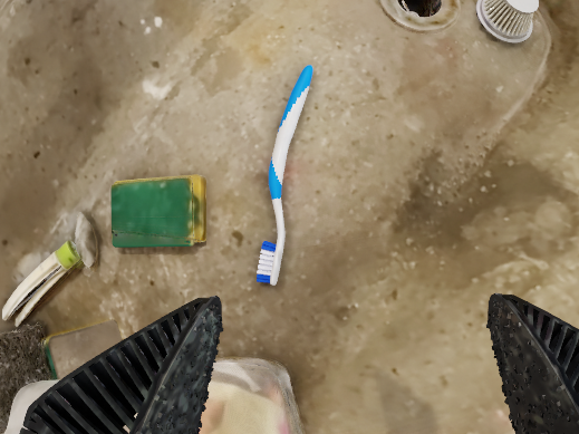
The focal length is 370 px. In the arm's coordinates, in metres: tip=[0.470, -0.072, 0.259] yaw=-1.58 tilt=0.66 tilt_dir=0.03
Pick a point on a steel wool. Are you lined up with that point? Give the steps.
Steel wool: pixel (18, 366)
Spot straight below the gripper: (345, 242)
Offset right in the picture ≈ -0.328 m
Offset up in the picture ≈ -0.134 m
Picture right, in the arm's axes = (cos(yaw), sin(yaw)) = (cos(-1.58), sin(-1.58)) = (-0.009, -1.000)
Picture up, in the arm's axes = (-sin(yaw), cos(yaw)) = (1.000, -0.009)
Move = offset right × picture right + offset up × picture up = -0.328 × (-0.009, -1.000) + (-0.134) × (1.000, -0.009) = (-0.131, 0.329) m
Goal = tip + move = (0.470, -0.072) + (-0.131, 0.329) = (0.339, 0.257) m
Length of the move = √((-0.131)² + 0.329²) = 0.354 m
Lined up (within 0.02 m)? 0.354 ≥ 0.02, so no
